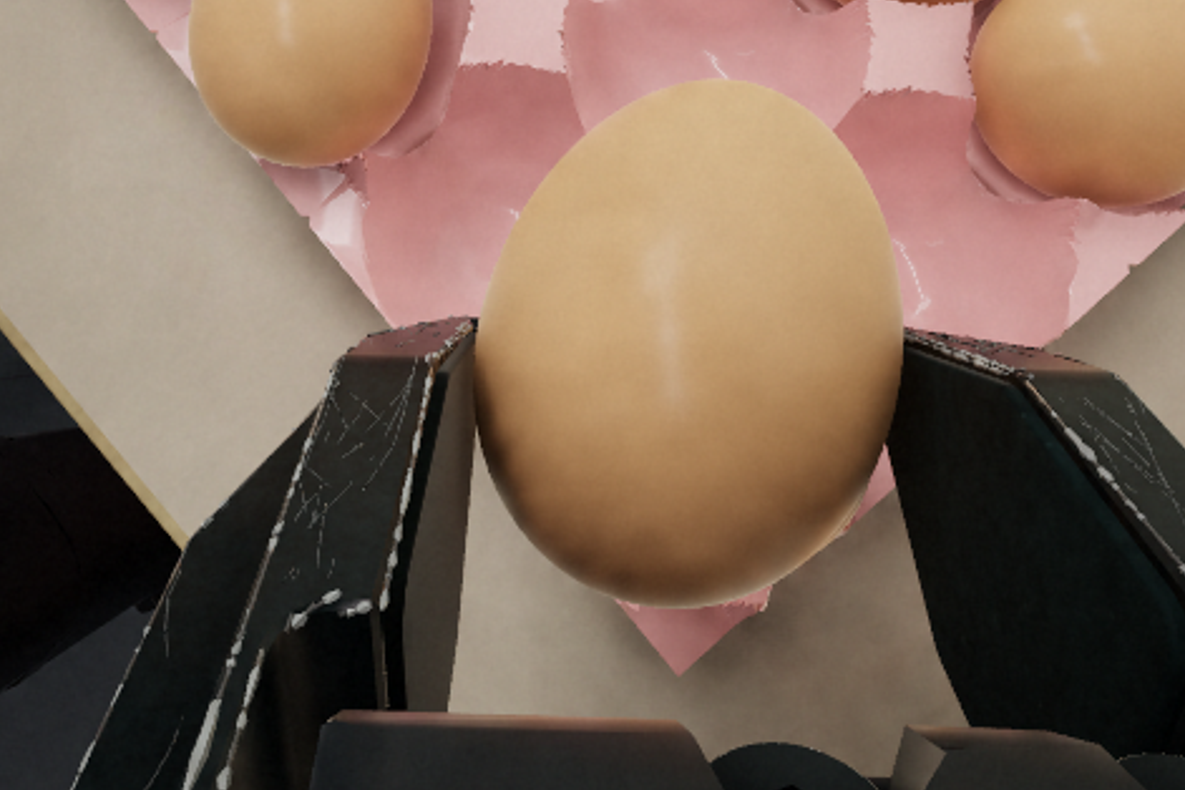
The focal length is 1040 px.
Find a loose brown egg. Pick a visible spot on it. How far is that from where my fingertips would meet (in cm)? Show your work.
Where the fingertips would meet: pixel (672, 343), depth ≈ 10.7 cm
Loose brown egg: pixel (622, 401), depth ≈ 8.1 cm
Ahead = object depth - fingertip depth = 8.1 - 10.7 = -2.6 cm
Right of the fingertips ≈ -0.8 cm
Down from the fingertips ≈ 0.3 cm
Straight-line distance = √(ahead² + right² + down²) = √((-2.6)² + (-0.8)² + 0.3²) = 2.7 cm
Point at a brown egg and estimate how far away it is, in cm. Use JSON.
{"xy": [1135, 76], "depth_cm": 14.8}
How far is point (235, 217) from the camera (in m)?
0.201
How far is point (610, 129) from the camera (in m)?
0.095
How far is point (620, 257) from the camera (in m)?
0.084
